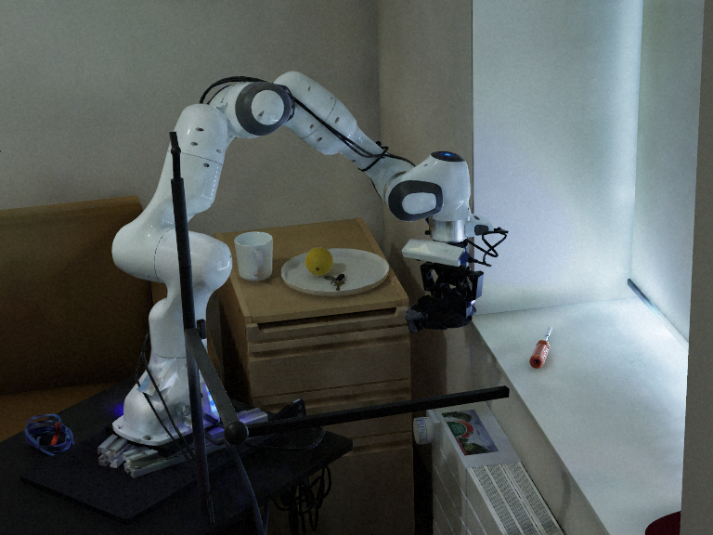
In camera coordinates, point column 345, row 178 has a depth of 4.89 meters.
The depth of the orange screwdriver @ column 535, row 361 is 3.78 meters.
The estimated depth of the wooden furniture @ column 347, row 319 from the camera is 4.22 meters.
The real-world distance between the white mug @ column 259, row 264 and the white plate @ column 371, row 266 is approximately 0.30 meters.
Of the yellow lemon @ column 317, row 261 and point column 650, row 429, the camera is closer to point column 650, row 429.
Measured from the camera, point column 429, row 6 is 4.14 meters away.
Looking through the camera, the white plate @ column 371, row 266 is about 4.41 meters away.
